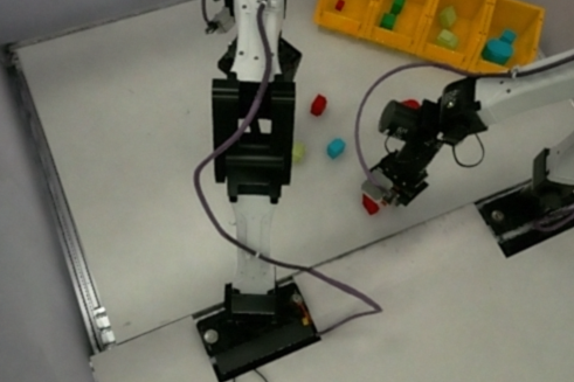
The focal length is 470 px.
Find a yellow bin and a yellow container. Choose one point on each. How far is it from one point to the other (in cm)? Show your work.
Yellow bin: pixel (463, 2), depth ≈ 108.6 cm
Yellow container: pixel (415, 15), depth ≈ 111.7 cm
Gap across the image ≈ 10.4 cm
Depth gap = 111.7 − 108.6 = 3.1 cm
Straight-line distance = √(gap across the image² + depth gap²) = √(10.4² + 3.1²) = 10.9 cm
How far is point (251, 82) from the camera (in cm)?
50.7
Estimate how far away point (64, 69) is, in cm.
101.6
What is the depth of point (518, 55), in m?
1.09
